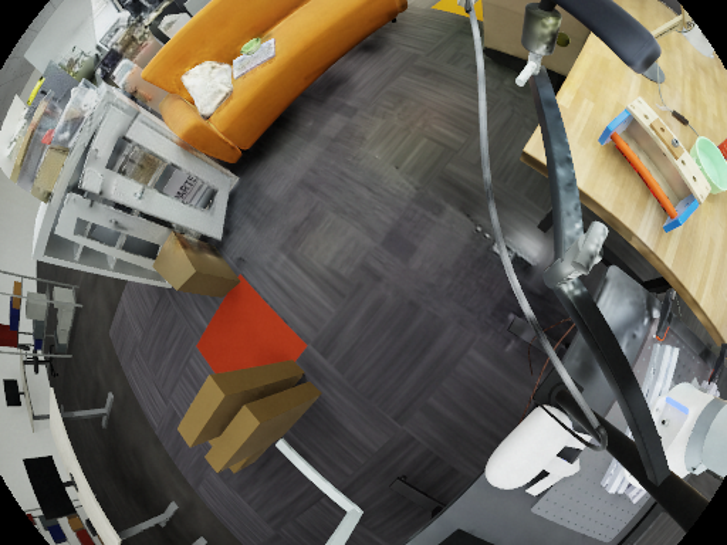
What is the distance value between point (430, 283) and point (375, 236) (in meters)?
0.352

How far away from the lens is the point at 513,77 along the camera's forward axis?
129.1cm

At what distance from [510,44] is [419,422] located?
205.4 centimetres

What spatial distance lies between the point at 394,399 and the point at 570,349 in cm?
95.1

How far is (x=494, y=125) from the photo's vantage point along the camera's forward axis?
128.7 centimetres

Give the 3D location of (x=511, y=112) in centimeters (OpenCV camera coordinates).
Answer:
(82.1, -88.4, 126.7)

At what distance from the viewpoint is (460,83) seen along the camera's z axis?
138.6cm

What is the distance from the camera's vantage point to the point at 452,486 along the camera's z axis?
105.9 cm

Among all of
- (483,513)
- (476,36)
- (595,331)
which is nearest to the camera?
(476,36)

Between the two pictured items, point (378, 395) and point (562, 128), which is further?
point (378, 395)

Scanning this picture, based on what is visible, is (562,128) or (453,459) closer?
(562,128)

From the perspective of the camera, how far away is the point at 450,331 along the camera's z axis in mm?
1205

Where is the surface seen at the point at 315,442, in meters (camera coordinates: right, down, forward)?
(-0.247, 0.881, 1.296)

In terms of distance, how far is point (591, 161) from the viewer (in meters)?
0.450

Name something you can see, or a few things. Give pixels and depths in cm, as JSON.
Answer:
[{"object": "wooden toy", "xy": [660, 171], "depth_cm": 37.0}, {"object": "white rounded capsule", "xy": [520, 459], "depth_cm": 34.7}]

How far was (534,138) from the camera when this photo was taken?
497 mm

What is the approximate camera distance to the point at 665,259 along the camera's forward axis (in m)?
0.366

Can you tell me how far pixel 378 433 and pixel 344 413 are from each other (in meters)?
0.193
